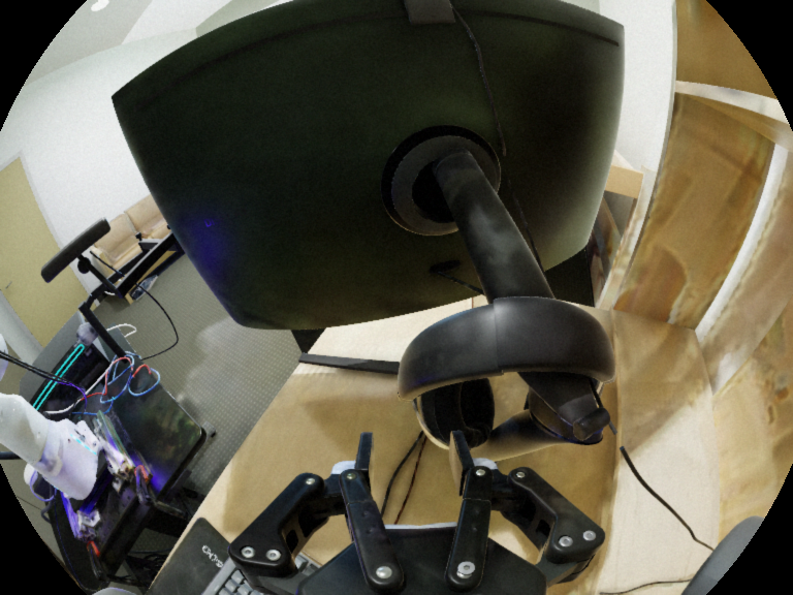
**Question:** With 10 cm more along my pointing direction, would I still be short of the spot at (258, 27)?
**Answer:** no

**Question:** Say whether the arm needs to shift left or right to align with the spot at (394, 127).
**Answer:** left

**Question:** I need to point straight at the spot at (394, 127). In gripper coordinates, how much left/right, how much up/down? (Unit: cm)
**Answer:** left 1.1 cm, then up 22.6 cm

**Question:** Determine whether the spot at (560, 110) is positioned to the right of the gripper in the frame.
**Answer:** yes

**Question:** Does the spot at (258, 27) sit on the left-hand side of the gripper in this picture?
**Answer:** yes

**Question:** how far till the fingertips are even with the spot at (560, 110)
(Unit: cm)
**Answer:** about 11.5 cm

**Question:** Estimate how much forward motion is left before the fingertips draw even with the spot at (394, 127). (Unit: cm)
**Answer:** about 9.6 cm

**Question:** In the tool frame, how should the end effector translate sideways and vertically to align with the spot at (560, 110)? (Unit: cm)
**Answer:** right 16.9 cm, then up 27.9 cm

